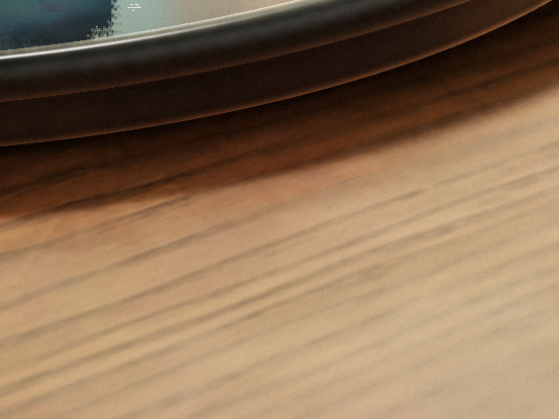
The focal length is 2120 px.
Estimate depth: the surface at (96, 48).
401 millimetres
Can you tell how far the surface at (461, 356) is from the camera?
341 millimetres
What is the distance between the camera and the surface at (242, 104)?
428 millimetres
